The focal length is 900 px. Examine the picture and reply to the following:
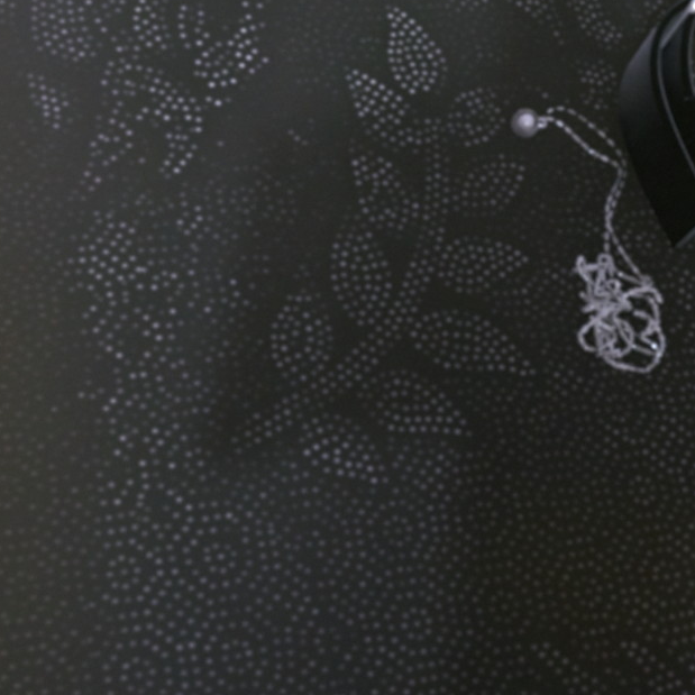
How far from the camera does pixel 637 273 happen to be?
27.8cm

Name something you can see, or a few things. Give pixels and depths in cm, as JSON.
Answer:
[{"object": "silver chain necklace", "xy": [600, 301], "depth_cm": 27.0}]

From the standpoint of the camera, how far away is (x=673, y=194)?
278 mm

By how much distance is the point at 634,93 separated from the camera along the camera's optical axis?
28.8 centimetres

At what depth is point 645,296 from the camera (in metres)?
0.274

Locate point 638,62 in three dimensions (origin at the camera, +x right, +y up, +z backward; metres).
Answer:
(0.089, 0.086, -0.291)

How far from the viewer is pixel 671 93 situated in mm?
286

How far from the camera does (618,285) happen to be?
0.273 meters

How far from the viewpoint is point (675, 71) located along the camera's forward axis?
28.6 centimetres

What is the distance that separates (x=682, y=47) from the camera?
0.934 feet
